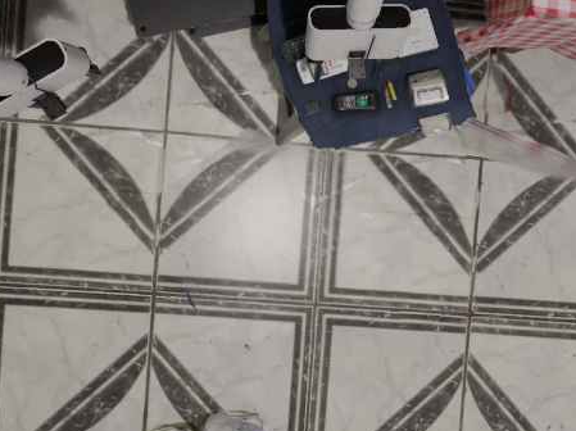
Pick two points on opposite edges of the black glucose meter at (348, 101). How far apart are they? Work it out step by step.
True size ≈ 9.7 cm
Opposite edges: (331, 101), (379, 101)
Size in pixels = 379 - 331 = 48 px
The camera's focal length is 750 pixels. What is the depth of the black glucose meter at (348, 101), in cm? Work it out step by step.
Depth = focal length · true size / size in pixels = 750 · 9.7 / 48 = 151.6 cm
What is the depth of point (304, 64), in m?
1.489
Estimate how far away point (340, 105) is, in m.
1.489
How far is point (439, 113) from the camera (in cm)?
151.9
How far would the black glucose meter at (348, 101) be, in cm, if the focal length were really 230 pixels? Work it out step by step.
Depth = focal length · true size / size in pixels = 230 · 9.7 / 48 = 46.5 cm
